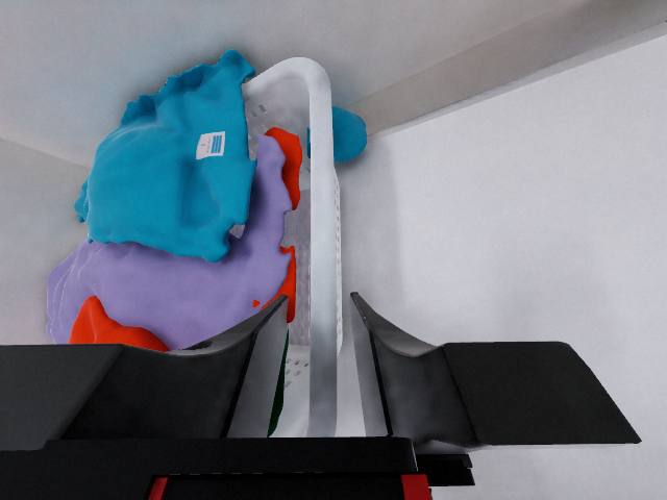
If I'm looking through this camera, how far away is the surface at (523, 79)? 19.1 cm.
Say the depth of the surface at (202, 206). 16.1 cm.
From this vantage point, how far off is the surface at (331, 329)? 11.6 cm.
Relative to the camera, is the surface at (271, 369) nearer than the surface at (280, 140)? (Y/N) Y.
